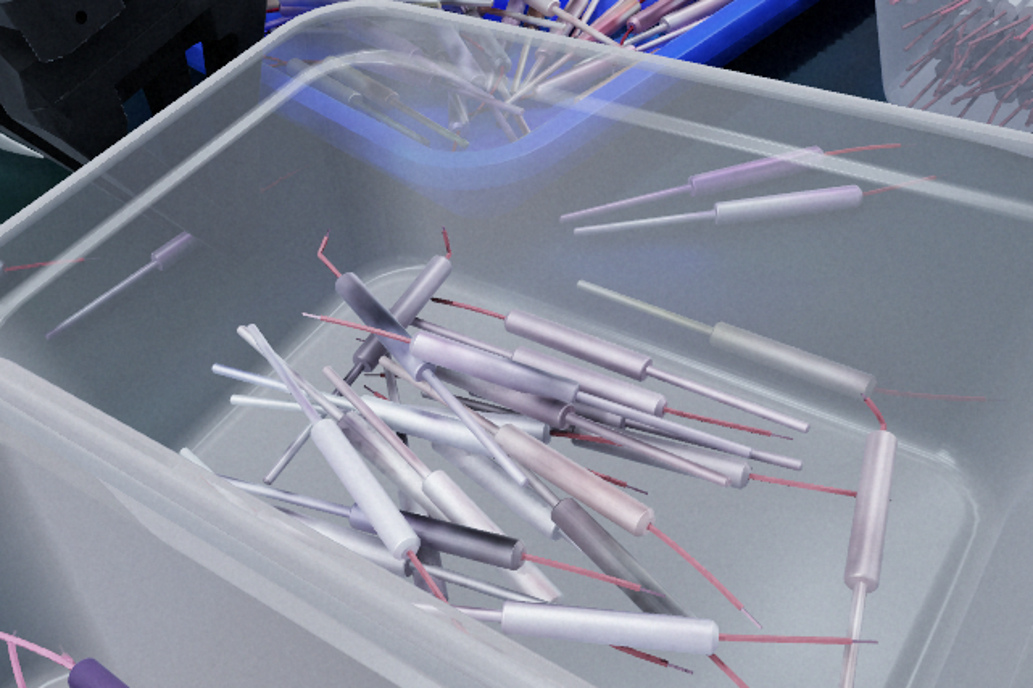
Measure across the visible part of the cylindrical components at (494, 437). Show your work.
Physical size ≈ 13.9 cm
Edges: (240, 336), (875, 590)
Apparent size = √((875 − 240)² + (590 − 336)²) = 684 px
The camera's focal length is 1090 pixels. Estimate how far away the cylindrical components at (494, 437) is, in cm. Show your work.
Distance from the camera = focal length × physical size / apparent size = 1090 × 13.9 / 684 = 22.2 cm
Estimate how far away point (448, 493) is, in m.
0.213
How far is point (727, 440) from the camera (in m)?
0.217
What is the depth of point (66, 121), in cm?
22.8
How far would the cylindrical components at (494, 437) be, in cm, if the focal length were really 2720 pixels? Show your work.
Distance from the camera = focal length × physical size / apparent size = 2720 × 13.9 / 684 = 55.3 cm
